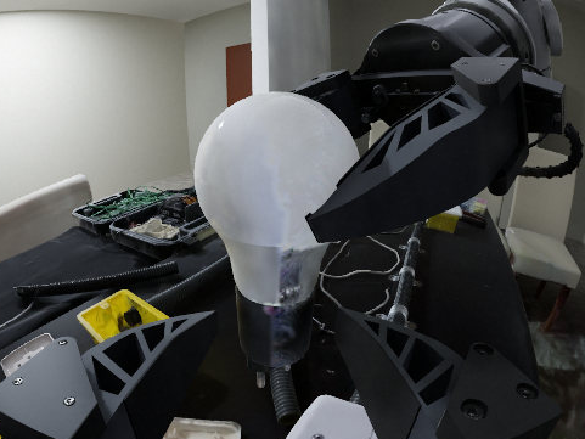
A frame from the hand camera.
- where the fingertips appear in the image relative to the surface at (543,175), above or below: below
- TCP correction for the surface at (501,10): 0.138 m to the right, then 0.174 m up
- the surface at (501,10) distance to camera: 0.098 m
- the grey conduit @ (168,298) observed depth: 0.343 m
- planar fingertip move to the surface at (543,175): 0.169 m to the right, then 0.072 m up
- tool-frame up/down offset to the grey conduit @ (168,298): 0.082 m down
